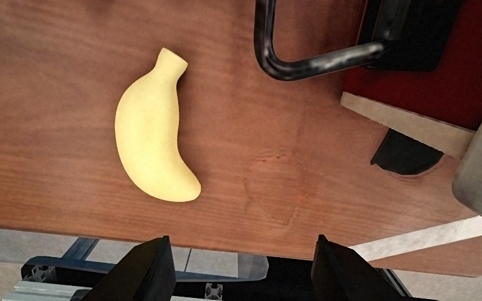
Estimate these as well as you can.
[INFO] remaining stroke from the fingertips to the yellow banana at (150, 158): 4.9 centimeters.
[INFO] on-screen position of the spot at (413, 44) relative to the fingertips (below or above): Above.
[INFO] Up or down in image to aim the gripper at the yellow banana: Up.
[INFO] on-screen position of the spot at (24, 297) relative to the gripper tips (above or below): Below.
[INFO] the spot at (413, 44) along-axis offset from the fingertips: 3.1 centimeters.
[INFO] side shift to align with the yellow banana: Left 5.2 centimeters.
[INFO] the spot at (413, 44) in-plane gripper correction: Right 6.4 centimeters, then up 7.3 centimeters.
